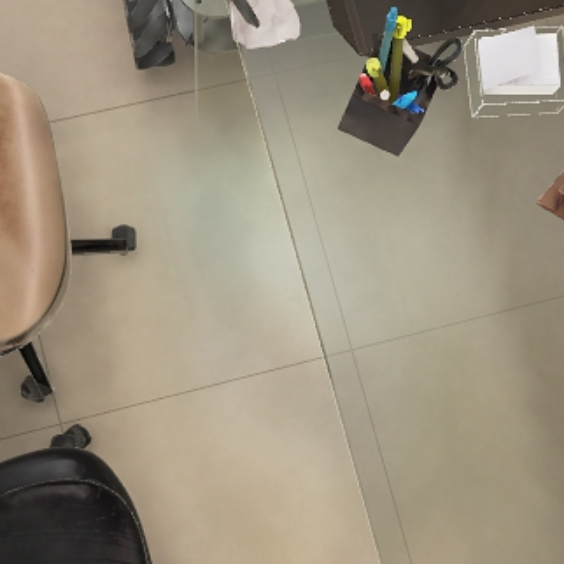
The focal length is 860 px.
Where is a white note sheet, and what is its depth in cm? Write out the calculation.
Location: (494, 51)
Endpoints: (480, 65), (537, 50)
Apparent size = √((537 − 480)² + (65 − 50)²) = 59 px
Actual size ≈ 6.9 cm
Distance from the camera = focal length × actual size / apparent size = 860 × 6.9 / 59 = 100.6 cm
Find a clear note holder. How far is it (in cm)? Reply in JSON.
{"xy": [526, 104], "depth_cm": 98.8}
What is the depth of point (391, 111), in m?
0.91
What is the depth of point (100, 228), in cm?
172.6
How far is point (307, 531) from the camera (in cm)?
168.9
